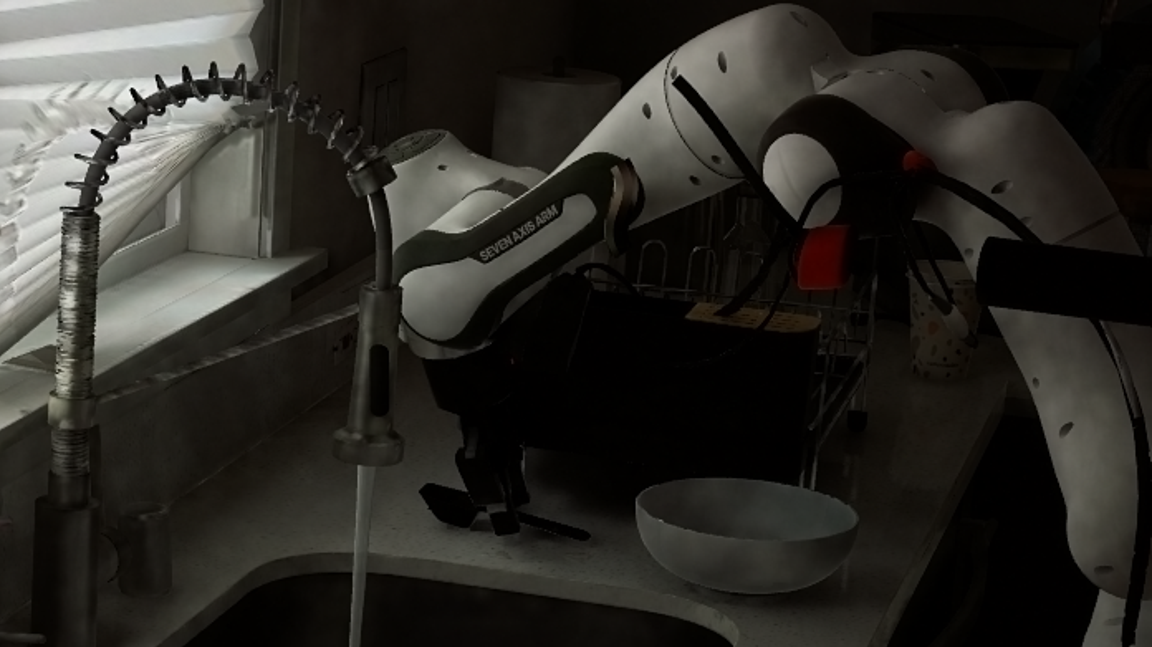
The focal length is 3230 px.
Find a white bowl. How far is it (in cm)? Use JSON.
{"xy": [800, 522], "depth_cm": 272.9}
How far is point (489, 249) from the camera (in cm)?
245.4
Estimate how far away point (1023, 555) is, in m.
3.53
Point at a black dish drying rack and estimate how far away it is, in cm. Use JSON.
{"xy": [696, 457], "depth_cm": 278.5}
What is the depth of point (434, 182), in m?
2.58
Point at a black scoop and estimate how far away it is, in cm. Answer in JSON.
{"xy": [442, 502], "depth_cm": 276.0}
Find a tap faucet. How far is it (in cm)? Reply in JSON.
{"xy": [58, 523], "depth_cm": 234.2}
